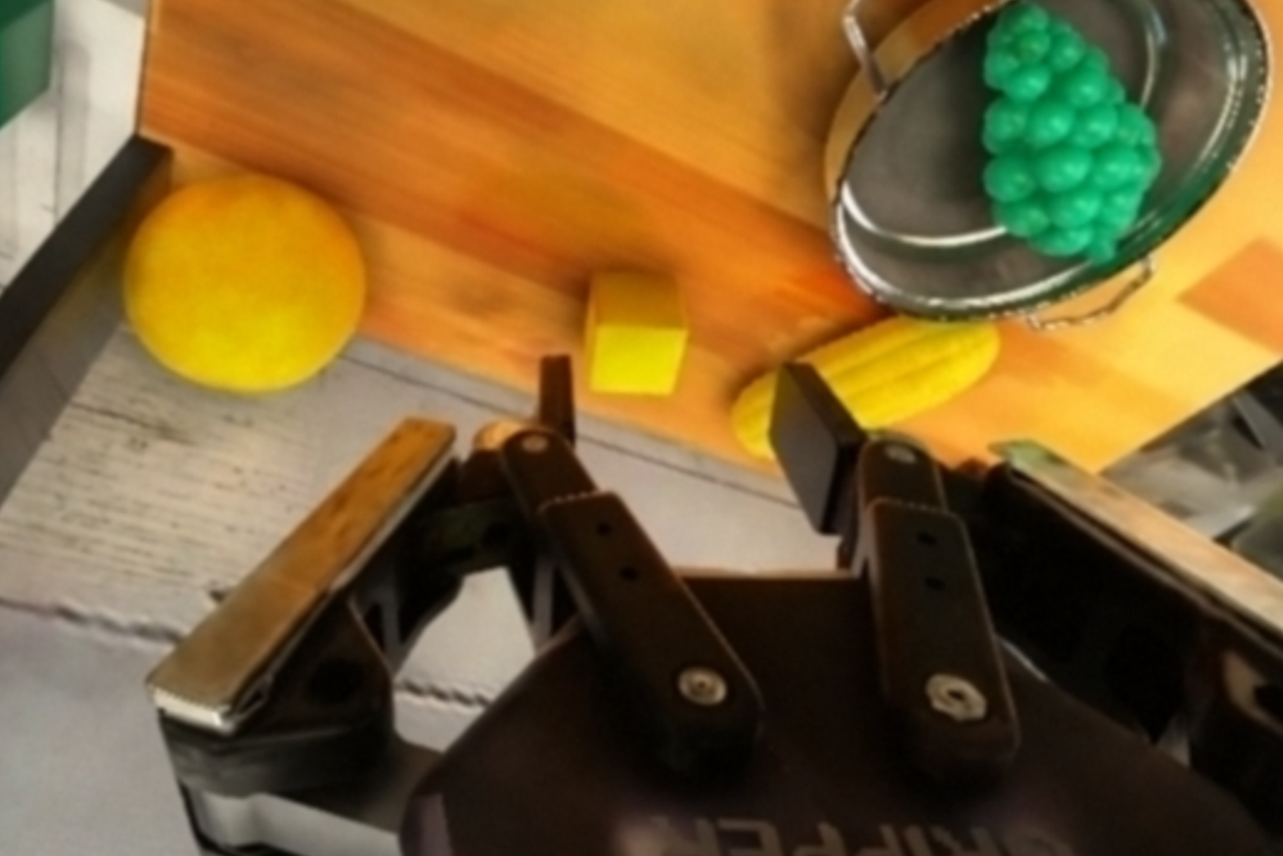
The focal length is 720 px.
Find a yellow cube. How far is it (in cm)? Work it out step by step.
Position in the image: (643, 361)
Edges: (634, 391), (638, 273)
Apparent span = √((638 − 634)² + (391 − 273)²) = 118 px
True span ≈ 4.0 cm
Depth = focal length × true span / apparent span = 720 × 4.0 / 118 = 24.4 cm
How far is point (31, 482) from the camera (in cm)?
18.3
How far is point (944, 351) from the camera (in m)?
0.23
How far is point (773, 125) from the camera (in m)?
0.21
